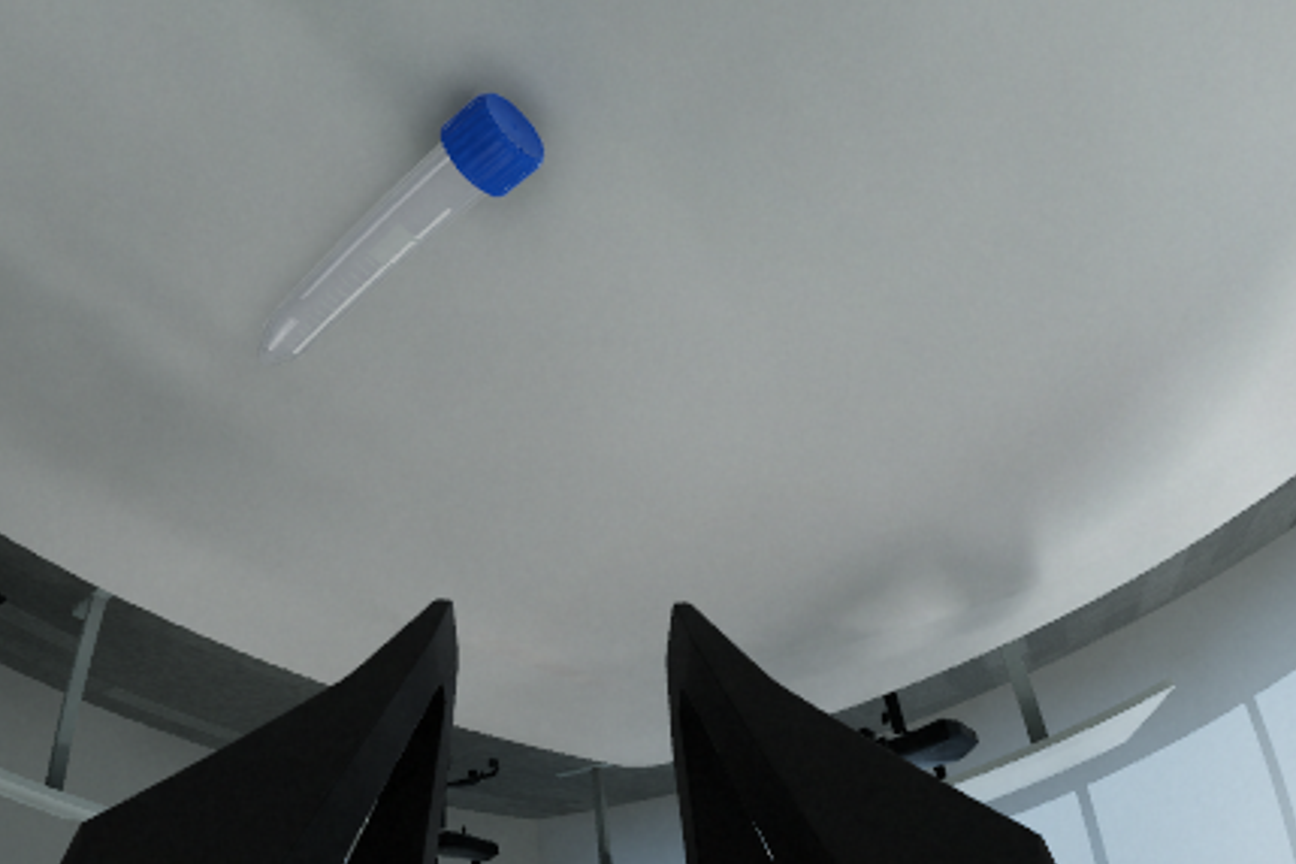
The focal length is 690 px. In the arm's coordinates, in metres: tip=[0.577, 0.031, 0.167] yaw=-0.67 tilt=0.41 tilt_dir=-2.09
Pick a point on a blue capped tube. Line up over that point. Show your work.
Blue capped tube: pixel (306, 321)
Going straight down, the gripper lands at: (542, 271)
Error right in the picture: about -0.062 m
Error up in the picture: about -0.001 m
Picture right, in the arm's axes = (cos(yaw), sin(yaw)) = (cos(-0.67), sin(-0.67)) = (0.784, -0.621)
Picture up, in the arm's axes = (-sin(yaw), cos(yaw)) = (0.621, 0.784)
Move = error right * picture right + error up * picture up = -0.062 * (0.784, -0.621) + (-0.001) * (0.621, 0.784) = (-0.049, 0.038) m
Target = tip + move = (0.577, 0.031) + (-0.049, 0.038) = (0.528, 0.069) m
Length of the move = sqrt((-0.049)^2 + 0.038^2) = 0.062 m
Lined up before the move (within 0.02 m)? 0.062 >= 0.02, so no
